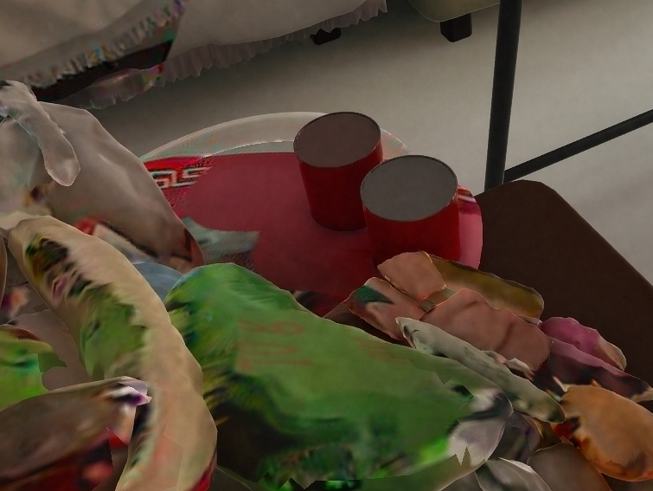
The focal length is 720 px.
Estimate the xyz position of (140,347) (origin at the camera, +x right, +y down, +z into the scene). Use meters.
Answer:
(-0.086, 0.047, 0.331)

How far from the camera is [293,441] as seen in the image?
0.308 meters

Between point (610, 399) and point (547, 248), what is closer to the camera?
point (610, 399)

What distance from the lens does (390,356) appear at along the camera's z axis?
344mm

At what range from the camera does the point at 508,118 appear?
88.6 cm

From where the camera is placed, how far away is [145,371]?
317 millimetres

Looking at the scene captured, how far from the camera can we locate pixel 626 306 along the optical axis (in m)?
0.500

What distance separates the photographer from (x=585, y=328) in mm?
442

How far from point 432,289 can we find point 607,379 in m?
0.113

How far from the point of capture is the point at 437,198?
1.602 feet

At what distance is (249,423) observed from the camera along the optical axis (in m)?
0.317

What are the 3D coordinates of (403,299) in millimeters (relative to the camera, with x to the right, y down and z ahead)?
(47, 32, 436)

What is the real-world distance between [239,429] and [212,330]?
73 mm

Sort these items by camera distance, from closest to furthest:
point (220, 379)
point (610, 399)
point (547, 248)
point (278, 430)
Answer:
point (278, 430) < point (220, 379) < point (610, 399) < point (547, 248)

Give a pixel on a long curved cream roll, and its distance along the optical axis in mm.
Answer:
(103,333), 346 mm

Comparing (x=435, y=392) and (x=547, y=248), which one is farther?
(x=547, y=248)

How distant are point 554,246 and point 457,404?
272 mm

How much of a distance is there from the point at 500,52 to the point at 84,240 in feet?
1.834
